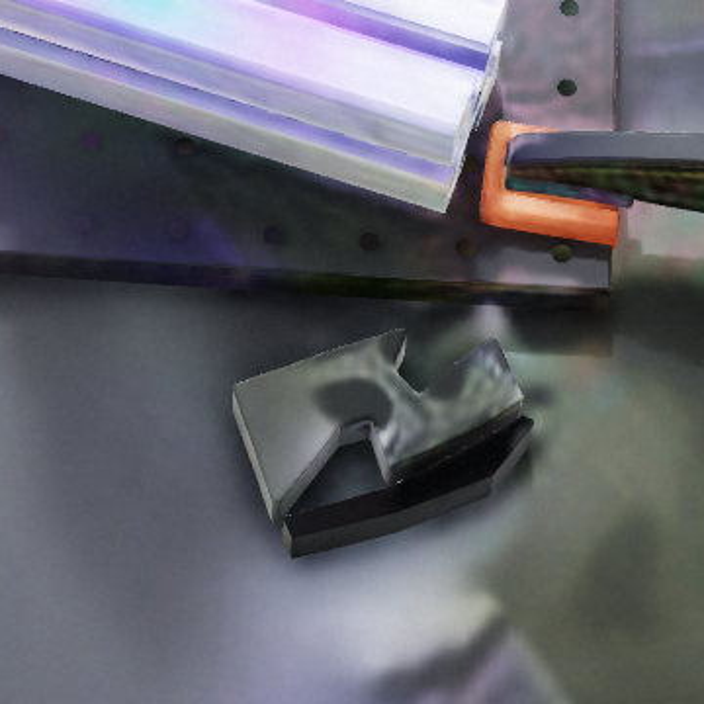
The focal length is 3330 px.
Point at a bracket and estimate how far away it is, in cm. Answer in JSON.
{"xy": [356, 397], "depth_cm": 84.4}
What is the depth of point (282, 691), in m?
0.824
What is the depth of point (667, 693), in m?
0.826
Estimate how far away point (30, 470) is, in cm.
85.0
